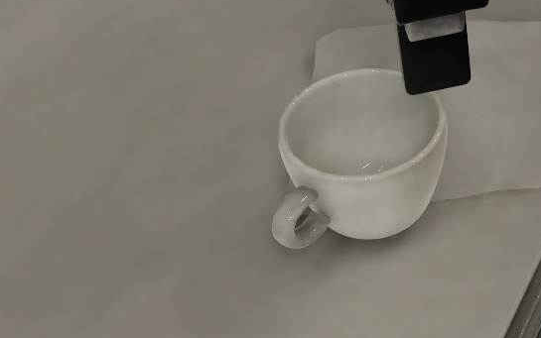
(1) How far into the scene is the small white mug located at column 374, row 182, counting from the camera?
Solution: Around 41 centimeters.
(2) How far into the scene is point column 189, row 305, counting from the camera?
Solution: Around 45 centimeters.
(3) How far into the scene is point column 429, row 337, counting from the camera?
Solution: Around 42 centimeters.
